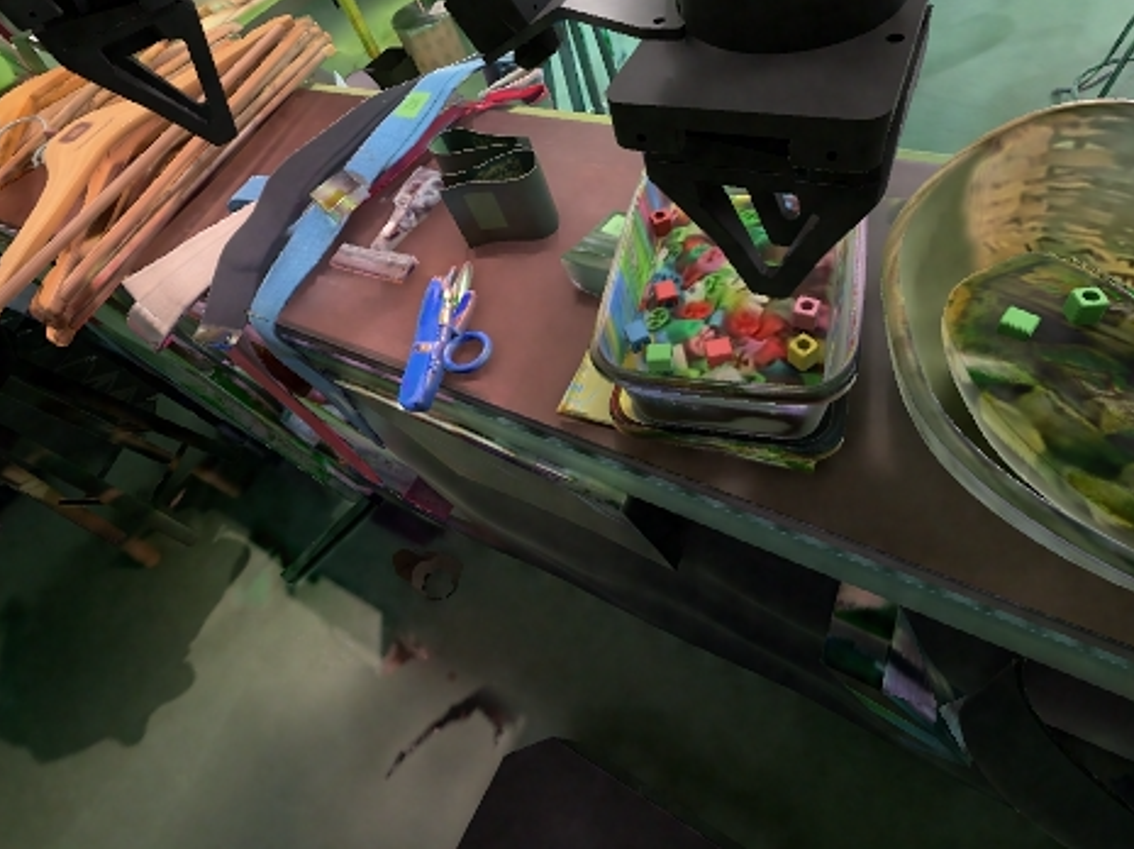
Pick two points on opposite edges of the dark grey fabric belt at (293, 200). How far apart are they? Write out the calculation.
Physical size ≈ 26.5 cm
Opposite edges: (194, 341), (367, 97)
Apparent size = sqrt((367 - 194)^2 + (341 - 97)^2) = 299 px
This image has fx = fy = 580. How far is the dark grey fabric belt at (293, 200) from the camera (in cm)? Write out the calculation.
Depth = focal length * physical size / apparent size = 580 * 26.5 / 299 = 51.4 cm
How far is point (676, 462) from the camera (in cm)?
31.6
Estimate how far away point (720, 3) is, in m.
0.133
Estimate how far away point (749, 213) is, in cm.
33.1
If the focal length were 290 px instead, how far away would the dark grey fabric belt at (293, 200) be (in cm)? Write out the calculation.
Depth = focal length * physical size / apparent size = 290 * 26.5 / 299 = 25.7 cm
